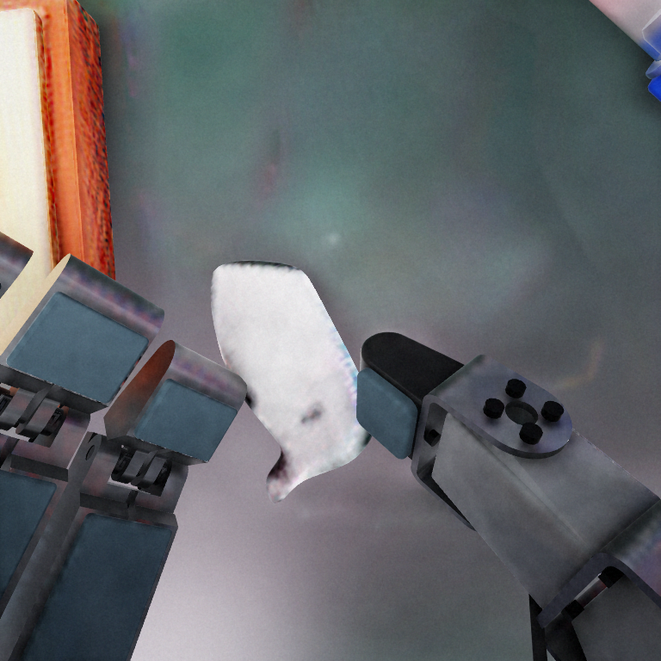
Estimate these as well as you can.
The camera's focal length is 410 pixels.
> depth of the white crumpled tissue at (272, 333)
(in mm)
approx. 118 millimeters
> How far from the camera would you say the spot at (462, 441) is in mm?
approx. 88 millimeters
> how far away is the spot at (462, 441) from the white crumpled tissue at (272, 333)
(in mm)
approx. 59 millimeters
